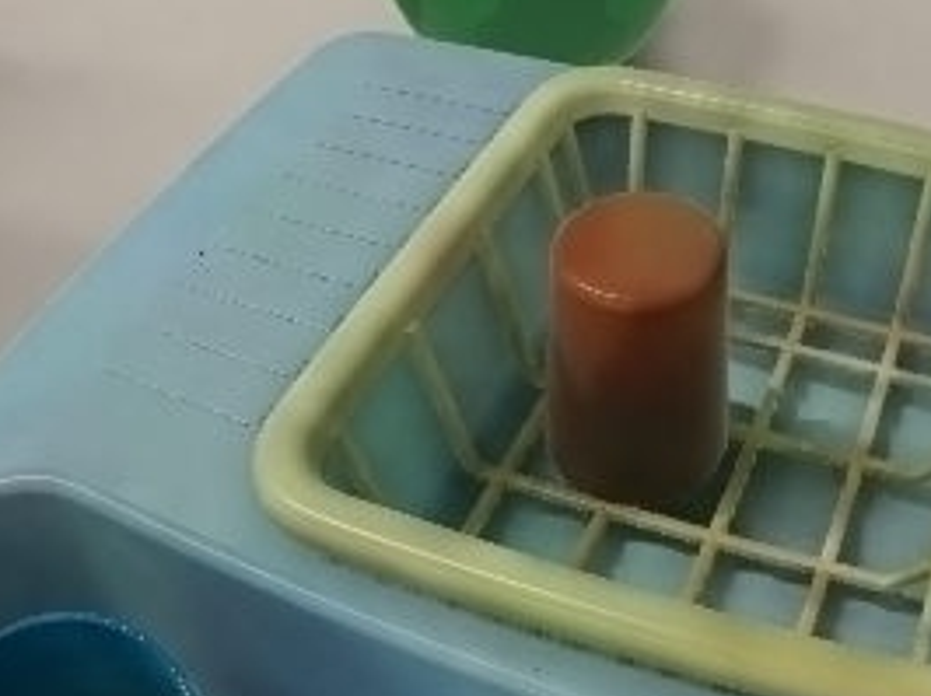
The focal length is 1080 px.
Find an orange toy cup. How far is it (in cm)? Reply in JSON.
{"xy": [628, 414], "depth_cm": 21.2}
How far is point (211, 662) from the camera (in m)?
0.197
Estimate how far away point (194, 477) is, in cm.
18.8
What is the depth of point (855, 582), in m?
0.216
